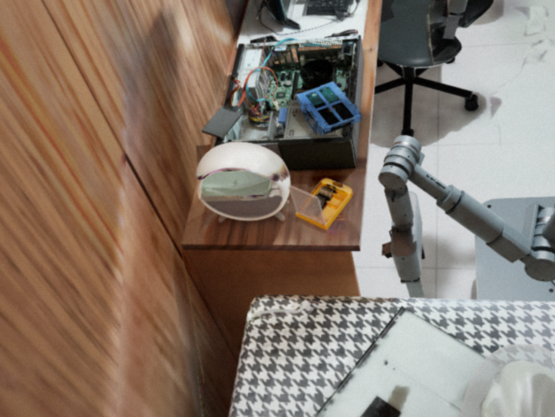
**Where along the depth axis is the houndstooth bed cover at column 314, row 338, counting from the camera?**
approx. 175 centimeters

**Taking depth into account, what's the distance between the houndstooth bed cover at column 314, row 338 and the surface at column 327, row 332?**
approx. 3 centimeters

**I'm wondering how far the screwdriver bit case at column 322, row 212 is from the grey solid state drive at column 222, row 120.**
approx. 41 centimeters

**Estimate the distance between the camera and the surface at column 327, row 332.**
approx. 176 centimeters

